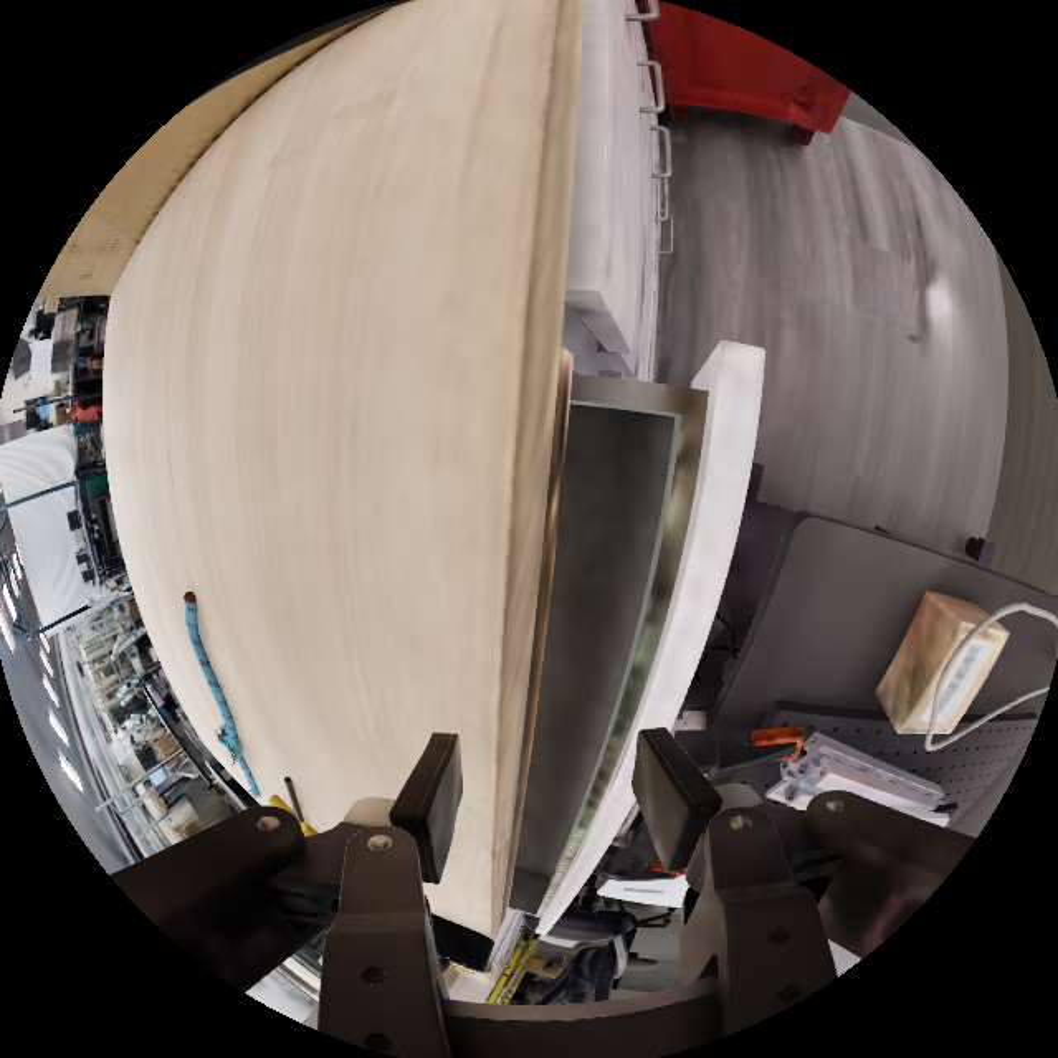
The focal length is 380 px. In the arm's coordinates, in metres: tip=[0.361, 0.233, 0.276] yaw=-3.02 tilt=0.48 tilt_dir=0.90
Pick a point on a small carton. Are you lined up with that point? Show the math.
Small carton: at (924, 635)
Going straight down, the gripper lands at: (627, 548)
Offset right in the image ≈ 0.232 m
Offset up in the image ≈ -0.027 m
Image right, in the arm's axes = (cos(yaw), sin(yaw)) = (cos(-3.02), sin(-3.02)) = (-0.993, -0.121)
Image up, in the arm's axes = (-sin(yaw), cos(yaw)) = (0.121, -0.993)
Move = offset right × image right + offset up × image up = 0.232 × (-0.993, -0.121) + (-0.027) × (0.121, -0.993) = (-0.234, -0.001) m
New position = tip + move = (0.361, 0.233) + (-0.234, -0.001) = (0.127, 0.232) m
Distance to move = √((-0.234)² + (-0.001)²) = 0.234 m
Lined up (within 0.02 m)? 0.234 ≥ 0.02, so no
